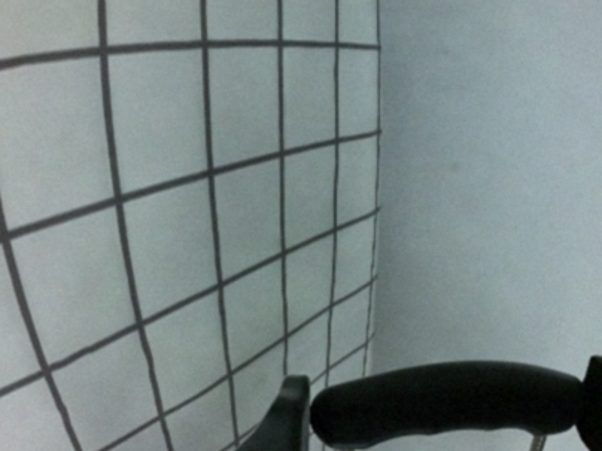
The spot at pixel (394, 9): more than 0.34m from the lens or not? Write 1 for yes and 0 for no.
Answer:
0
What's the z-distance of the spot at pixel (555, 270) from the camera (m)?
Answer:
Around 0.208m
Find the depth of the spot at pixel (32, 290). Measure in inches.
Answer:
Around 4.6in
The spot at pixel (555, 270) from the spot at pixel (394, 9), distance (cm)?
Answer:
Around 16.1cm
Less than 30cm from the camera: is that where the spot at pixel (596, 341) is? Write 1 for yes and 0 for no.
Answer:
1
